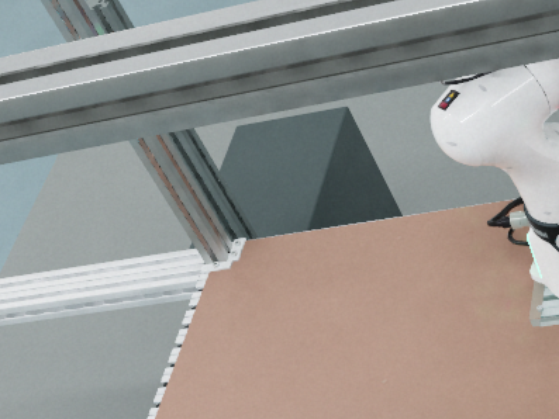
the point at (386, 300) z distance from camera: 2.37 m
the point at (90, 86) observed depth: 0.78 m
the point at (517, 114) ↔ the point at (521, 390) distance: 0.40 m
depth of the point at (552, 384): 2.11 m
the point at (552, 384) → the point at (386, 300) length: 0.35 m
